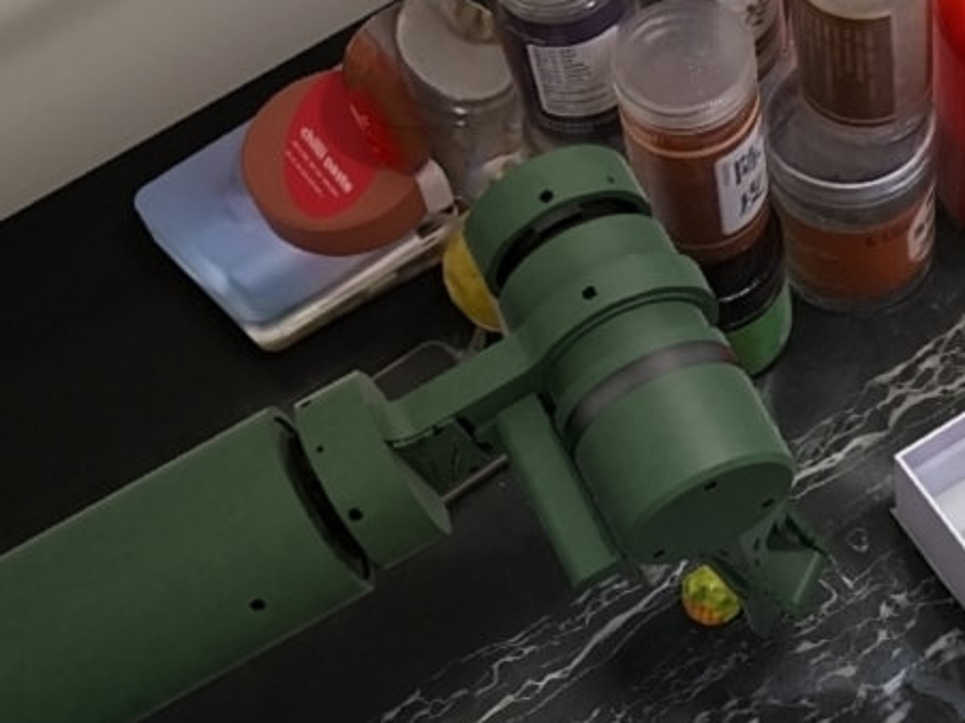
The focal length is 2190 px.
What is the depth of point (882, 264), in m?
1.027
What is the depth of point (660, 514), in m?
0.601
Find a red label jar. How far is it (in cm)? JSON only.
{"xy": [337, 189], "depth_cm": 104.4}
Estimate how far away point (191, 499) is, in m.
0.621
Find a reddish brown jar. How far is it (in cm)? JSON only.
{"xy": [702, 60], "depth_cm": 89.9}
